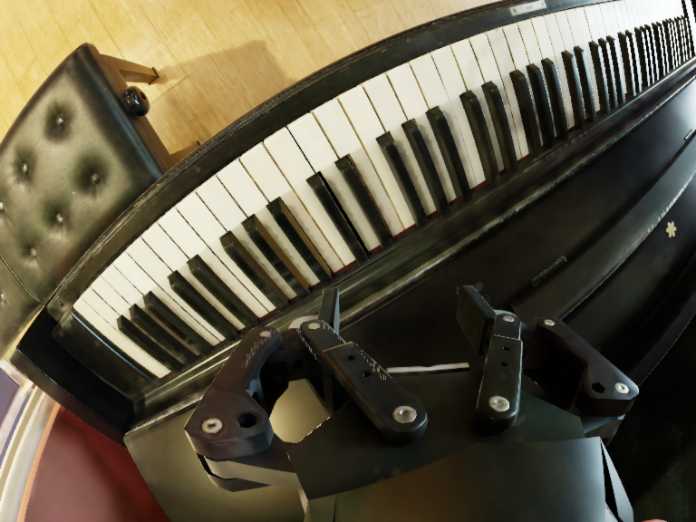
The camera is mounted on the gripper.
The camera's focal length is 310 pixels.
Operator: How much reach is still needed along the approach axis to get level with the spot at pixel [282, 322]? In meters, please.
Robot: 0.11 m
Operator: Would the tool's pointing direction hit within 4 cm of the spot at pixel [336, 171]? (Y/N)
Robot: N
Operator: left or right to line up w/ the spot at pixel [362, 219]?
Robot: left
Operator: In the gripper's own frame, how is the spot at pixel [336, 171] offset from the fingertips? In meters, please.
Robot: left: 0.04 m, then up: 0.07 m, then forward: 0.11 m
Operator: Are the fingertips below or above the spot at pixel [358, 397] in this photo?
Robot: above
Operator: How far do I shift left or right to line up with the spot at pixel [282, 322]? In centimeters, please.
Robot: left: 10 cm
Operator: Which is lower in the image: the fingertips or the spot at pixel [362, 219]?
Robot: the fingertips
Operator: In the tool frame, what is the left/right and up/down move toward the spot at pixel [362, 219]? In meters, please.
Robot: left: 0.02 m, then up: 0.02 m
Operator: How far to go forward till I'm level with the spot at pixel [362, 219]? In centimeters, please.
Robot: 13 cm
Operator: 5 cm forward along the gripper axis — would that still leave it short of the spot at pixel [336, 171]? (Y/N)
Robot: Y
